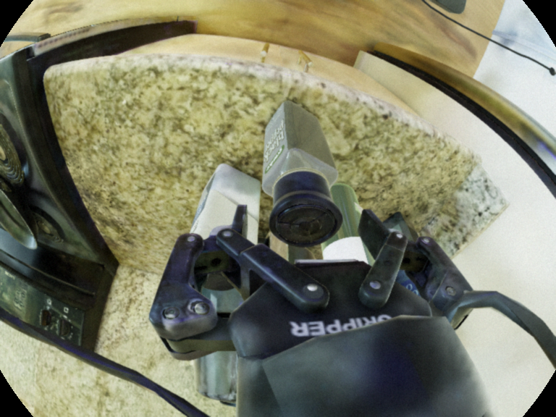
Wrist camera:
Query: Pick the farther one: the point at (169, 219) or the pepper container at pixel (288, 168).
Result: The point at (169, 219).
Query: How far is the point at (238, 195) from where the picture was taken?
Result: About 294 mm.
Query: How much distance separates the camera from the point at (133, 87)?
Result: About 219 mm.
Query: Depth-wise, the point at (397, 120) or the point at (112, 389): which comes first?
Result: The point at (397, 120).
Query: What's the as-the-crow-flies distance from the point at (133, 87) to the pepper container at pixel (288, 168)?
Result: About 240 mm.
Query: The point at (397, 120) from the point at (89, 140), distance?
Result: About 484 mm.
